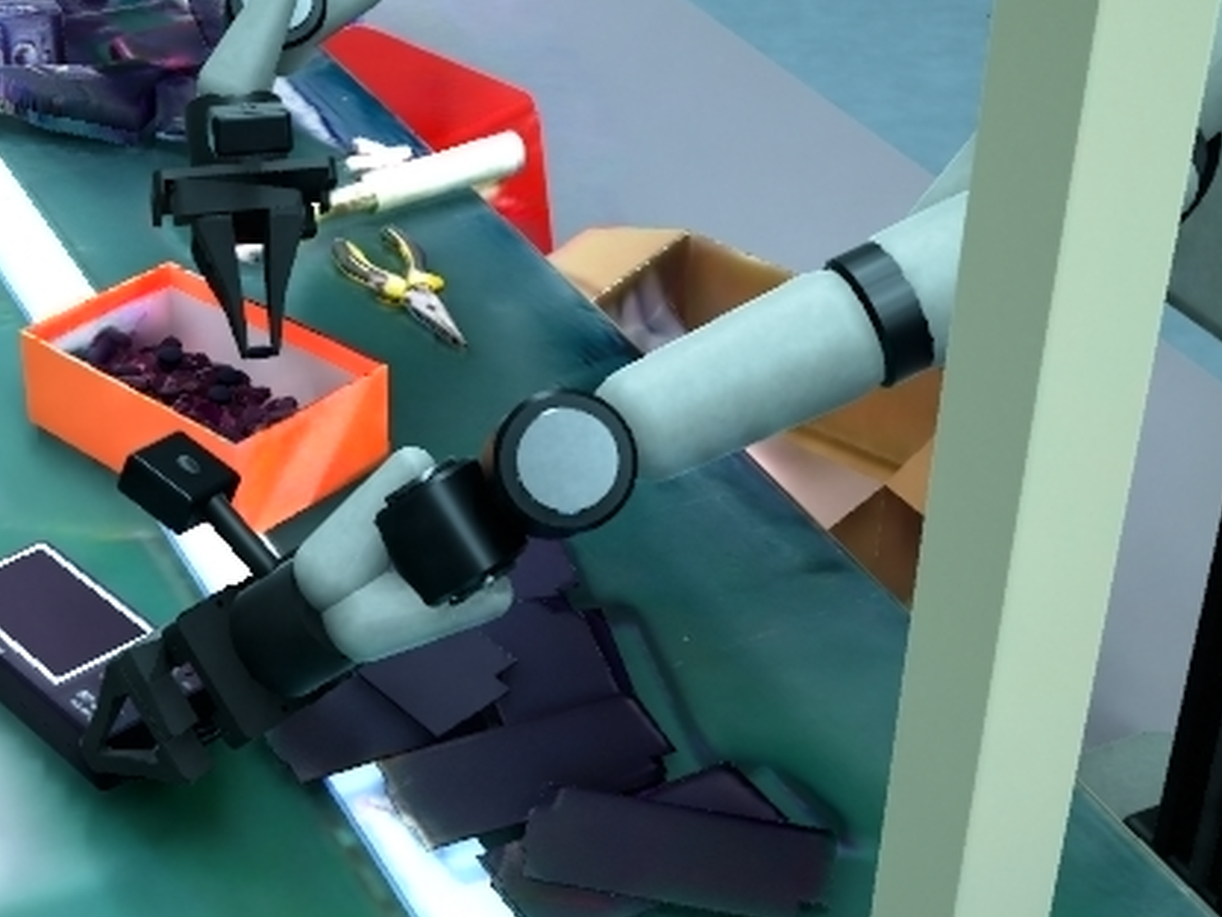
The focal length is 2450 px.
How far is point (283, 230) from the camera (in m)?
1.342
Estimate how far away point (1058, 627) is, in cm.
62.2
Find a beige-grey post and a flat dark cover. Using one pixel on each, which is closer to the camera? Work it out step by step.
Beige-grey post: at (1108, 89), depth ≈ 53.6 cm
Flat dark cover: at (612, 742), depth ≈ 119.7 cm
Depths: 53.6 < 119.7
Answer: beige-grey post
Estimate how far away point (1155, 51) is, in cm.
53.7
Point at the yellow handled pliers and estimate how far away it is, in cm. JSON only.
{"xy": [415, 277], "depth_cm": 157.4}
